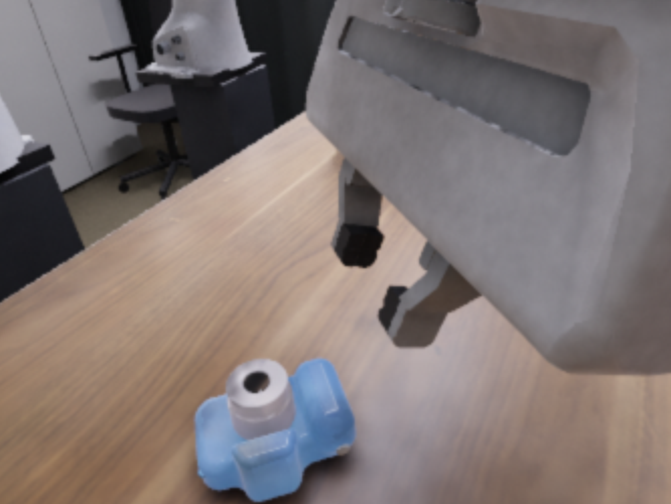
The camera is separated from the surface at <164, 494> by 21.4 centimetres.
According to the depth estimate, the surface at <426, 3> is 13.4 centimetres from the camera.
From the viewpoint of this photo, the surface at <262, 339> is 29.2 centimetres away.
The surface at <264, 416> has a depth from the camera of 20.6 centimetres.
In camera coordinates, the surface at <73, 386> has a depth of 26.7 centimetres.
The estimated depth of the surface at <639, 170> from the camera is 8.5 centimetres.
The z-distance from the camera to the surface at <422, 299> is 15.8 centimetres.
